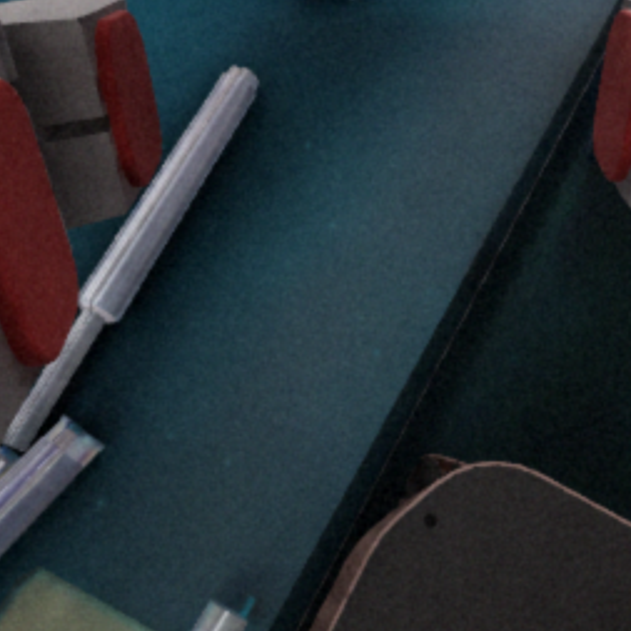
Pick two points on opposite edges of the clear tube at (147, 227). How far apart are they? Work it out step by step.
Real size ~ 13.0 cm
Edge pixels: (12, 447), (246, 67)
Apparent size = sqrt((246 - 12)**2 + (447 - 67)**2) = 446 px
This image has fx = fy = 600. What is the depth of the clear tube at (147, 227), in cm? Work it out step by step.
Depth = focal length * real size / apparent size = 600 * 13.0 / 446 = 17.5 cm
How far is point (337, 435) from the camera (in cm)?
16.7
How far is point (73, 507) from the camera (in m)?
0.149
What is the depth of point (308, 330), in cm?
17.8
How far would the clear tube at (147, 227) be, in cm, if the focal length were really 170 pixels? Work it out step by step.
Depth = focal length * real size / apparent size = 170 * 13.0 / 446 = 5.0 cm
